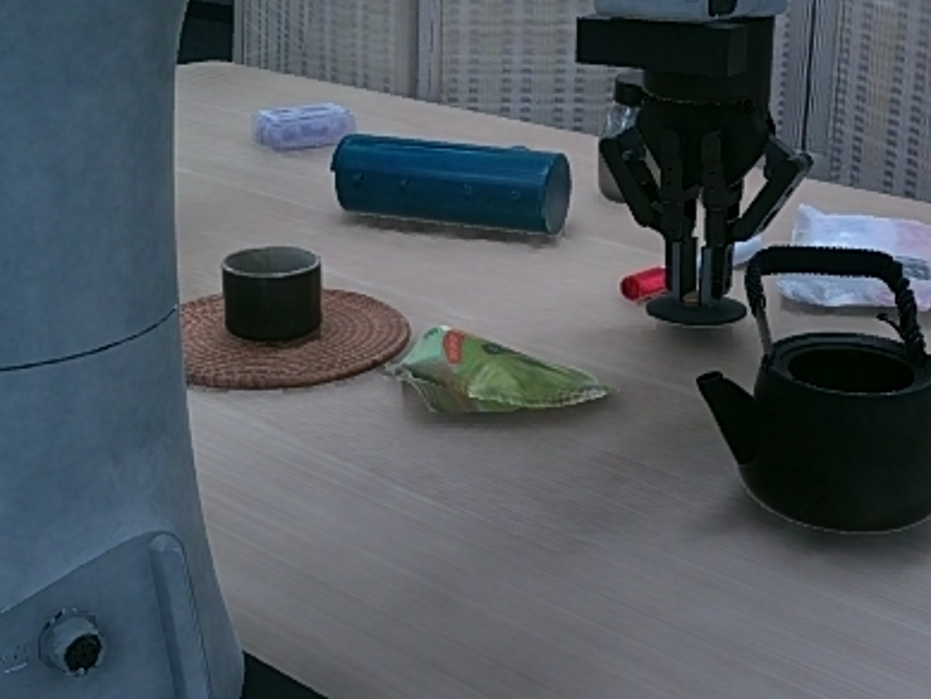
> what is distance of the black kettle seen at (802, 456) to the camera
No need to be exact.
0.62 m.
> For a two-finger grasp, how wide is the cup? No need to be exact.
0.06 m.
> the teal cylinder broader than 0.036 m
Yes.
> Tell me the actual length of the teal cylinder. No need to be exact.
0.18 m.
